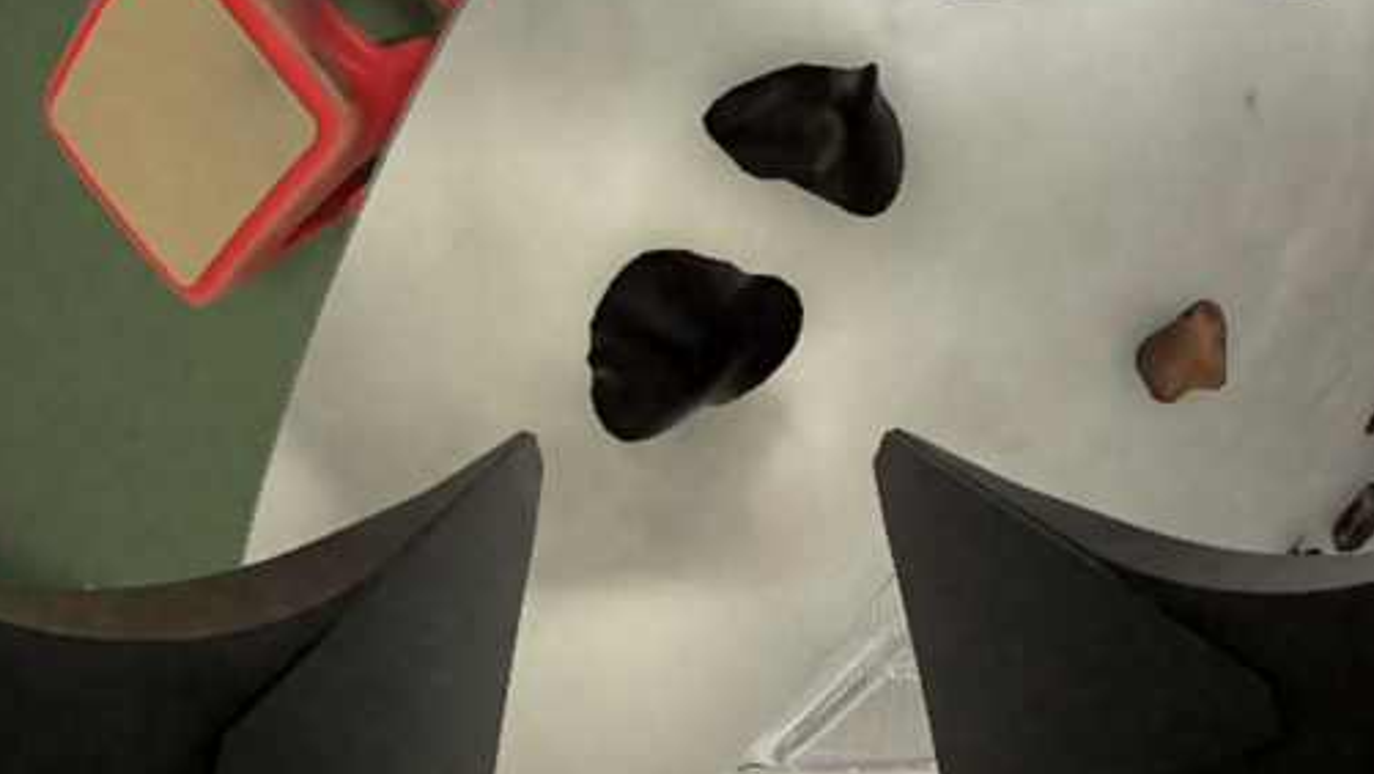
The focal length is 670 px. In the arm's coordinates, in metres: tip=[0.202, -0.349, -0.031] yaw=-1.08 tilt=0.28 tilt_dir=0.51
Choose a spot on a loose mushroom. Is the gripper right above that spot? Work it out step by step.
Loose mushroom: pixel (640, 327)
Going straight down, the gripper lands at: (707, 382)
Error right in the image ~ -0.014 m
Error up in the image ~ 0.013 m
Image right, in the arm's axes = (cos(yaw), sin(yaw)) = (cos(-1.08), sin(-1.08)) = (0.471, -0.882)
Image up, in the arm's axes = (-sin(yaw), cos(yaw)) = (0.882, 0.471)
Move = error right * image right + error up * image up = -0.014 * (0.471, -0.882) + 0.013 * (0.882, 0.471) = (0.005, 0.018) m
Goal = tip + move = (0.202, -0.349) + (0.005, 0.018) = (0.207, -0.331) m
Distance to move = sqrt(0.005**2 + 0.018**2) = 0.019 m
Lined up (within 0.02 m)? 0.019 < 0.02, so yes
